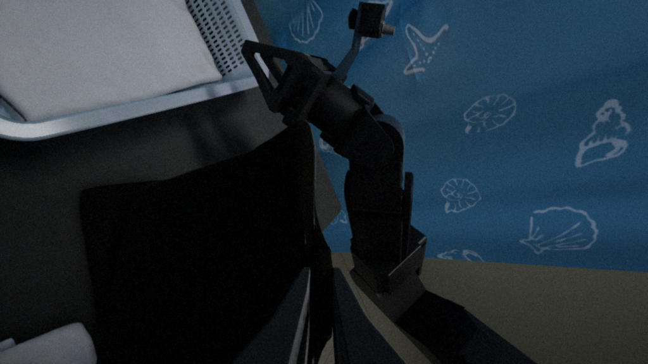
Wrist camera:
So is the white plastic basket at (20, 129) left of the fingers, or right of them?
Answer:
left
I'd like to know the vertical offset, gripper frame, from my fingers' line to the white plastic basket at (20, 129).
Answer:
1.2 inches up
fingertips to the white plastic basket at (20, 129), forward component along the approach axis only?
Answer:
about 5.3 inches
